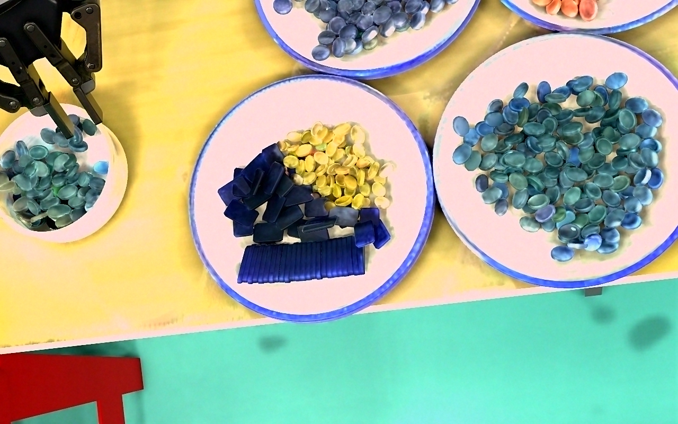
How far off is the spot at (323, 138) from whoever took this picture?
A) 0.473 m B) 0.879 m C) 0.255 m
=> B)
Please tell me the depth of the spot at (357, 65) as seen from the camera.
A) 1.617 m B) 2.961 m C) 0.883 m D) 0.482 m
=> C)
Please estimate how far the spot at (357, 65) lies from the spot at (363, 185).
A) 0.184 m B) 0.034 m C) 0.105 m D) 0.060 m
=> C)
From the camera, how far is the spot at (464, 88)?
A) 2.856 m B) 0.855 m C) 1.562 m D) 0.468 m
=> B)
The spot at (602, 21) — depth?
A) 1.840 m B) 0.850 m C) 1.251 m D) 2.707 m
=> B)
